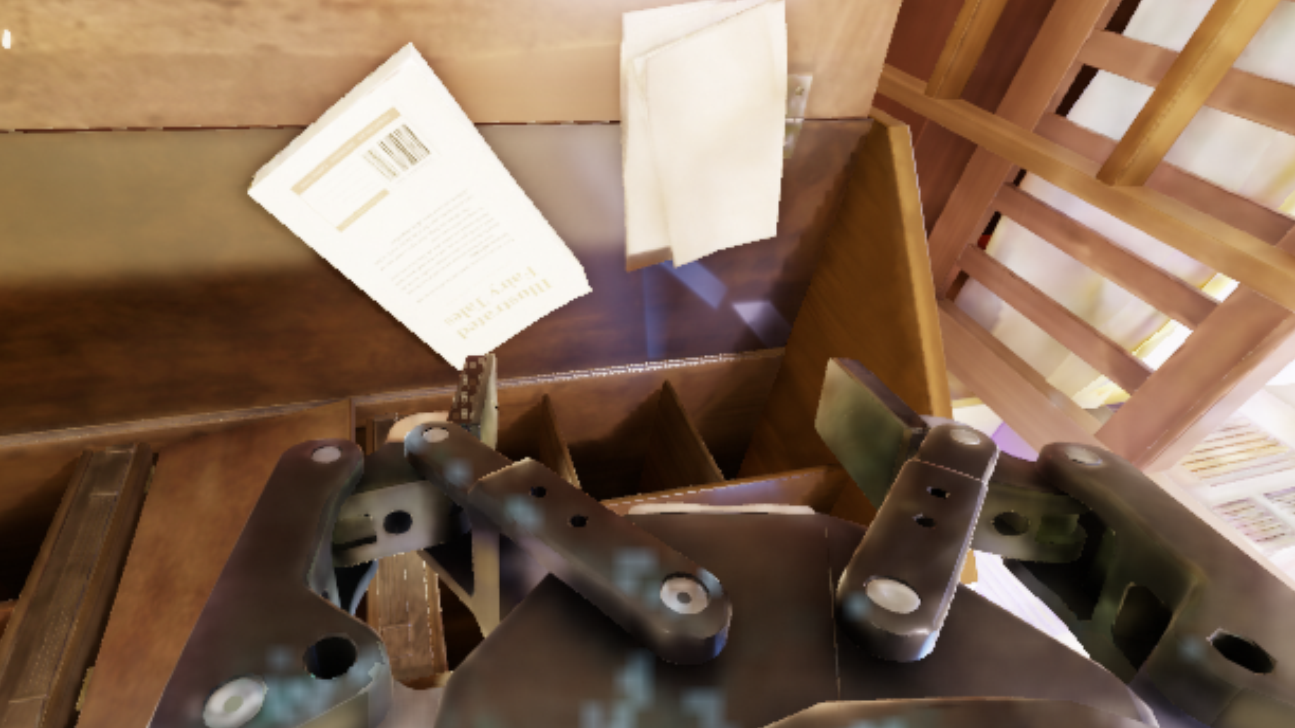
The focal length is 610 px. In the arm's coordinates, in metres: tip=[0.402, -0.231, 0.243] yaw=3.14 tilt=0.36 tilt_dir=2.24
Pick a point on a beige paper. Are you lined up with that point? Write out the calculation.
Beige paper: pixel (716, 58)
Where the gripper would land: (491, 72)
Error right in the image ≈ 0.142 m
Error up in the image ≈ 0.006 m
Image right, in the arm's axes = (cos(yaw), sin(yaw)) = (cos(3.14), sin(3.14)) = (-1.000, 0.002)
Image up, in the arm's axes = (-sin(yaw), cos(yaw)) = (-0.002, -1.000)
Move = error right · image right + error up · image up = 0.142 · (-1.000, 0.002) + 0.006 · (-0.002, -1.000) = (-0.142, -0.006) m
Goal = tip + move = (0.402, -0.231) + (-0.142, -0.006) = (0.260, -0.237) m
Distance to move = √((-0.142)² + (-0.006)²) = 0.142 m
Lined up (within 0.02 m)? 0.142 ≥ 0.02, so no
